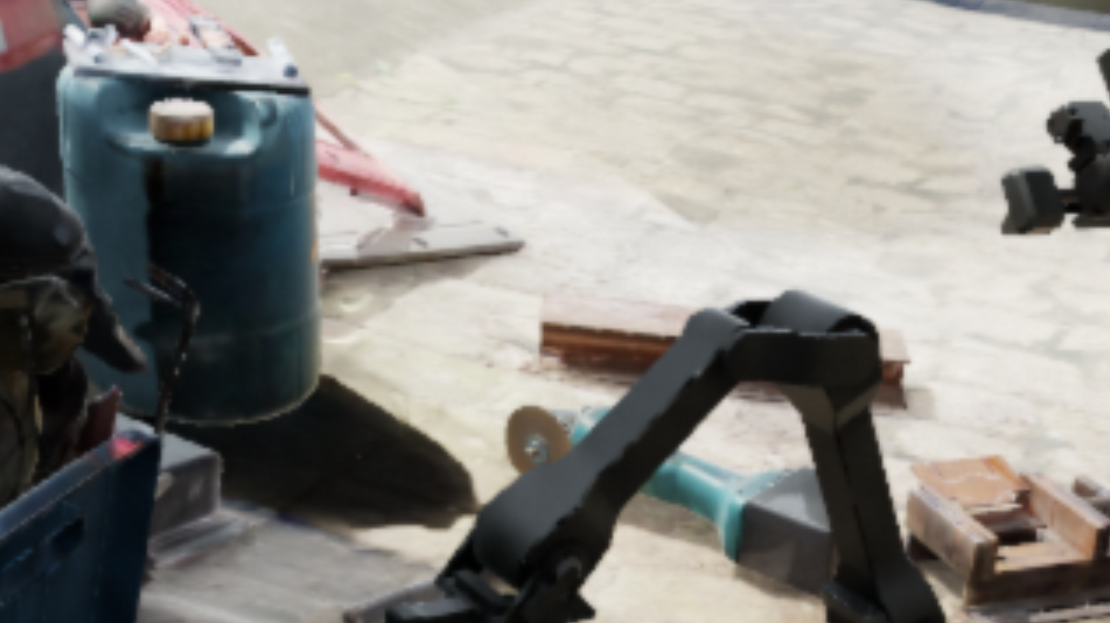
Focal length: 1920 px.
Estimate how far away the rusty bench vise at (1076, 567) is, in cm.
195.0
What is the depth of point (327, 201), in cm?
268.5
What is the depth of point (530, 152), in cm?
316.0
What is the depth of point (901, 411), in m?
2.30
